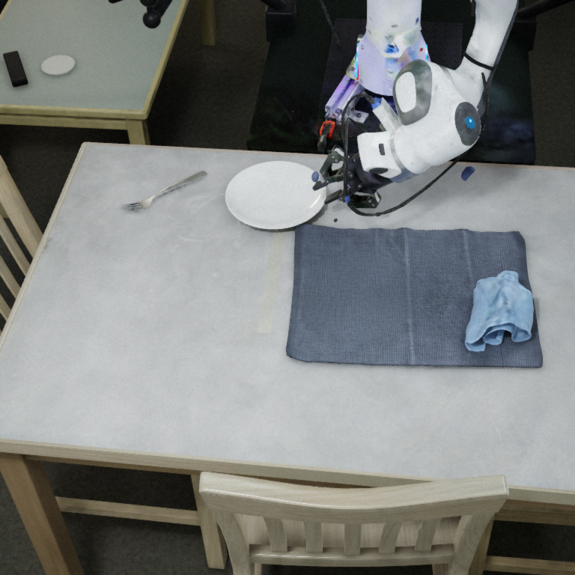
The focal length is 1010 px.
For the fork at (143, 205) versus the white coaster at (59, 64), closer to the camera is the fork.
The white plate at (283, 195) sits 6.5 ft from the camera.
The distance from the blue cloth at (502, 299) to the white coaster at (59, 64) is 5.5 ft.
